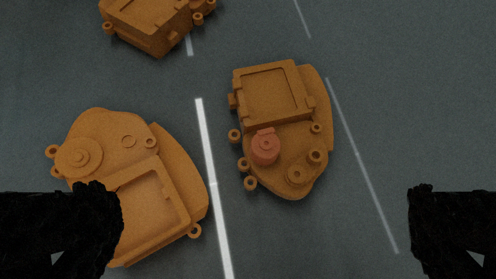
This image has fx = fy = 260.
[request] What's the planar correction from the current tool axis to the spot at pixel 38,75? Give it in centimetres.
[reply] left 17.2; up 5.1
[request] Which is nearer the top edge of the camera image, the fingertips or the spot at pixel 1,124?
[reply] The spot at pixel 1,124.
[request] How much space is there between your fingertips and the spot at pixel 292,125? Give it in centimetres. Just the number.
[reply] 10.6
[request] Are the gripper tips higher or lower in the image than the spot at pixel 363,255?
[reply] Higher.
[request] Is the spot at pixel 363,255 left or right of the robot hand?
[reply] right
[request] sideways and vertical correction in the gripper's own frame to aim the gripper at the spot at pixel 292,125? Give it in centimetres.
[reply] right 2.6; up 1.6
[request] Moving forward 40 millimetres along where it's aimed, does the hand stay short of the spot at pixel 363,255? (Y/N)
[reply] Y.
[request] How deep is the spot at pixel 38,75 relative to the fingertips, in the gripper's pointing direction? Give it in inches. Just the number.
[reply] 5.4
